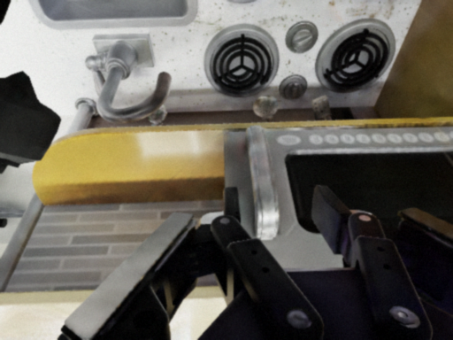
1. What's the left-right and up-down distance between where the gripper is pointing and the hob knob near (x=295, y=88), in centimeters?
right by 10.7 centimetres, up by 3.5 centimetres
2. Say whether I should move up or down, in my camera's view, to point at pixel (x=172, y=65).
up
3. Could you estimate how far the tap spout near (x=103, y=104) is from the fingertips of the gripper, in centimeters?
29.7 centimetres
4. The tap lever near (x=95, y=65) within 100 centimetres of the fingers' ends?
yes
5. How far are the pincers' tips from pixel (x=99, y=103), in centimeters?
30.6 centimetres
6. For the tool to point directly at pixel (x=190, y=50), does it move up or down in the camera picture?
up
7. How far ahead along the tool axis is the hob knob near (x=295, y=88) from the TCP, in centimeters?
39.8 centimetres
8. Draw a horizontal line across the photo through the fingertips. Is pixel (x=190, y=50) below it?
no
